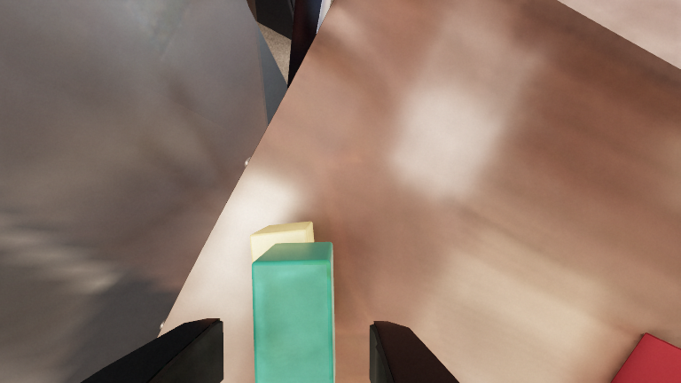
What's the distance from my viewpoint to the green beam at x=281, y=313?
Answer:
The green beam at x=281, y=313 sits about 0.079m away.
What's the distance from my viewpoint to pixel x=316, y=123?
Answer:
Pixel x=316, y=123 sits about 0.135m away.
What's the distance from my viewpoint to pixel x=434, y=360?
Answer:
Pixel x=434, y=360 sits about 0.056m away.
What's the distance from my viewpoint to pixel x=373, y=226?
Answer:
Pixel x=373, y=226 sits about 0.136m away.
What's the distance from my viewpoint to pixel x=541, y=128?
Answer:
Pixel x=541, y=128 sits about 0.136m away.
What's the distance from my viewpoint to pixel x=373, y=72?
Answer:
Pixel x=373, y=72 sits about 0.135m away.
